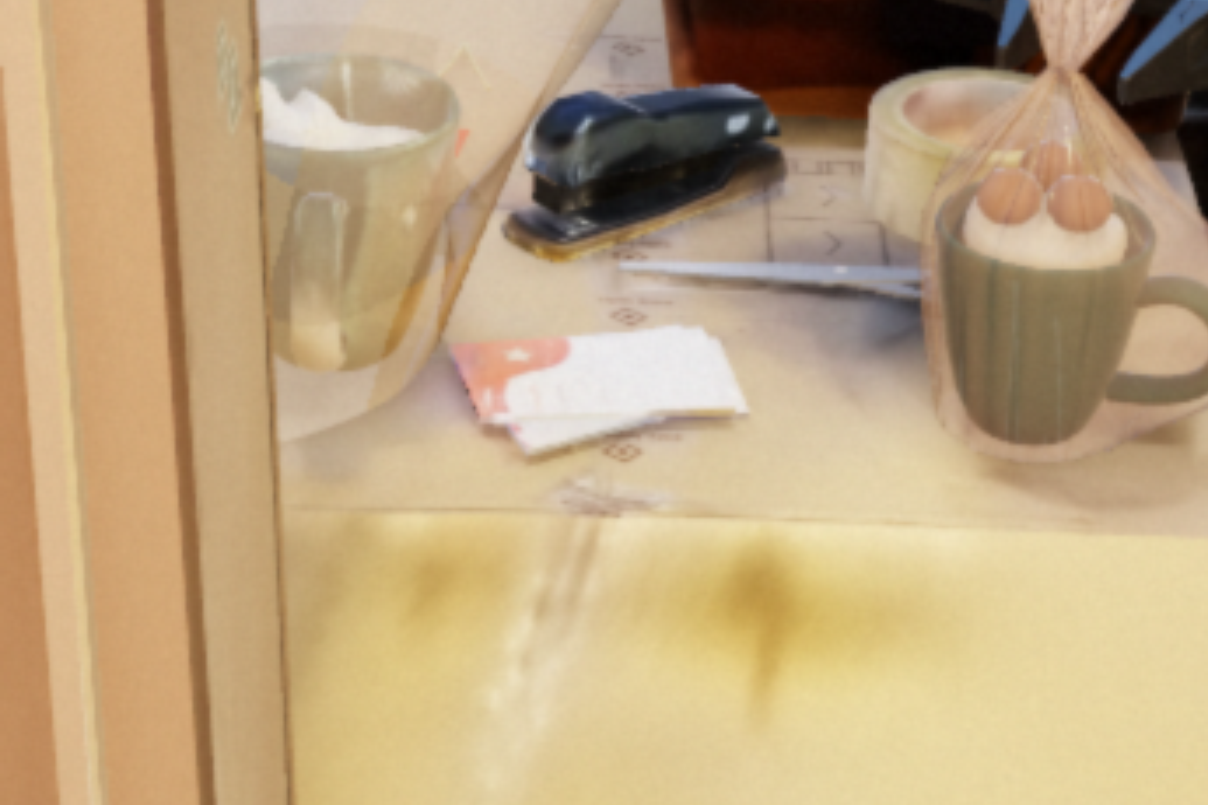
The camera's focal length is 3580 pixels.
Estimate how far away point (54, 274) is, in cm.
88.3
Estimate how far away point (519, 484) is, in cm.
131.9
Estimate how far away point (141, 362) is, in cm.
95.0
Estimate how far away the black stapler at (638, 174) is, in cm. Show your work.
Real span ≈ 6.3 cm
Edges: (610, 94), (657, 228)
Apparent span = √((657 − 610)² + (228 − 94)²) = 142 px
Distance = focal length × real span / apparent span = 3580 × 6.3 / 142 = 158.8 cm
